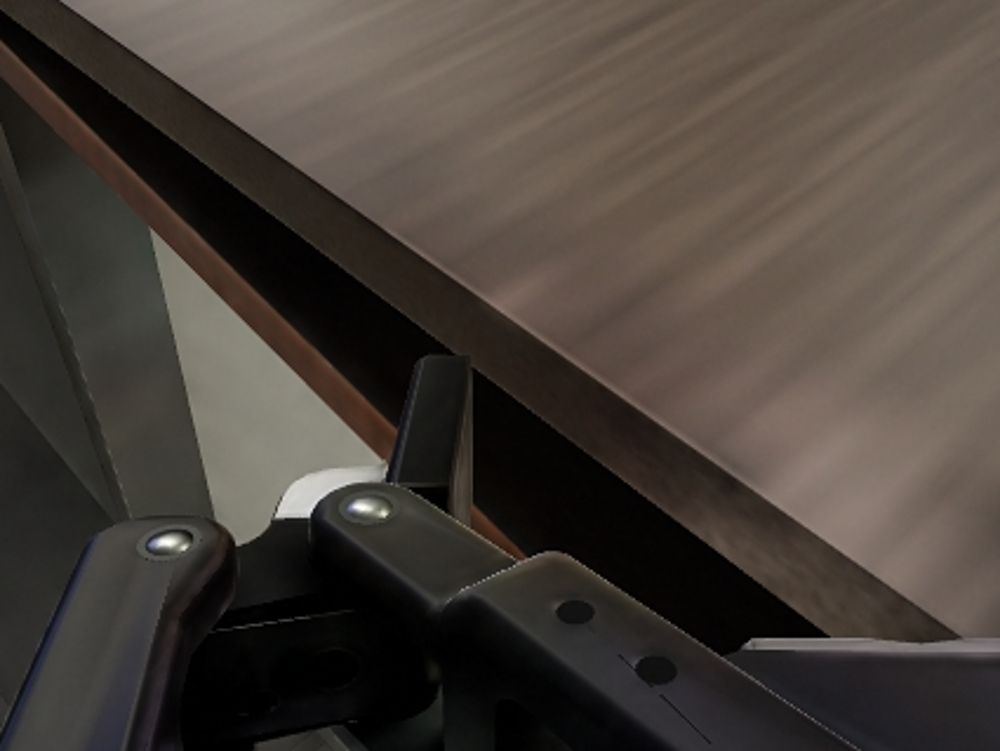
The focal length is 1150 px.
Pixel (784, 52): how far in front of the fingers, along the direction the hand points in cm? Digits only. 9.9
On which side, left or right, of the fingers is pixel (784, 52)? right
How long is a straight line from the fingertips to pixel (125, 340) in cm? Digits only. 34.6
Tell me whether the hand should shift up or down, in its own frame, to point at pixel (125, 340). down
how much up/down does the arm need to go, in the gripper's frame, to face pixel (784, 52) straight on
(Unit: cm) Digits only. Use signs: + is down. -3.2
